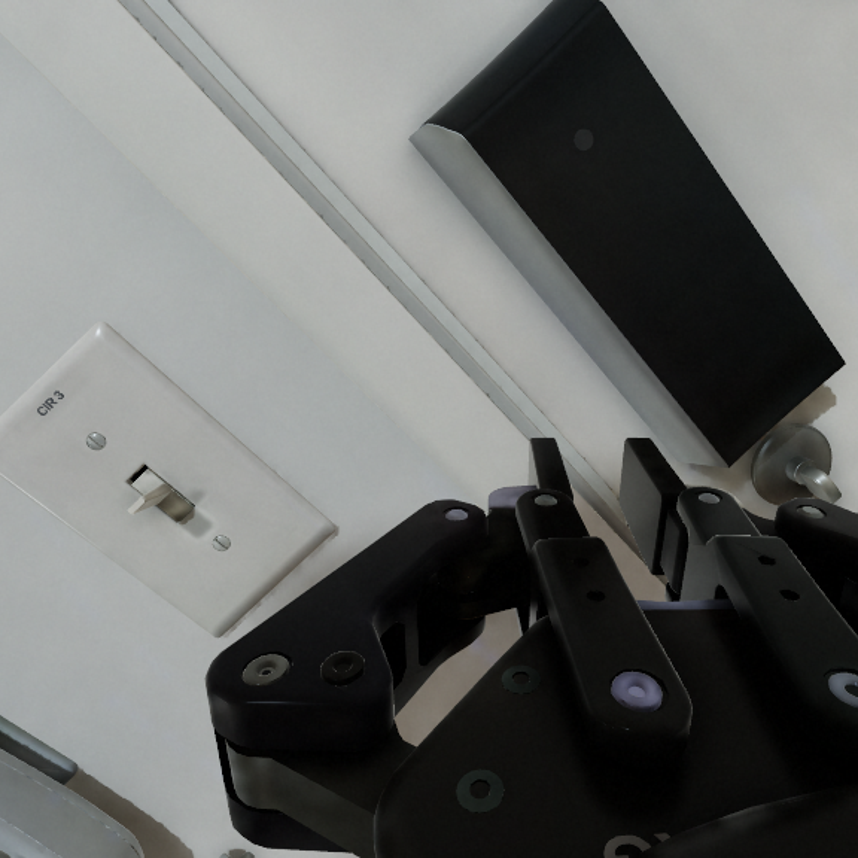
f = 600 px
Query: the move, not forward, that aims the claw at point (605, 328) (centimeters)?
Result: 1.7 cm right, then 2.7 cm up
Query: Based on this wrist cam shot, is the light switch at pixel (105, 425) left of where the TCP is now? (Y/N)
Result: Y
Query: pointing line of jaws within 4 cm of point (566, 328)
(Y/N)
Result: Y
Query: Could you estimate how far the light switch at pixel (105, 425) is from the camera (centimeters)?
Result: 22.2 cm
Query: Point (605, 328): how far in front of the fingers, along the direction the hand points (centimeters)?
Result: 6.8 cm
Query: How far is point (259, 399) from where the fingertips are (centimeters)?
Result: 13.5 cm
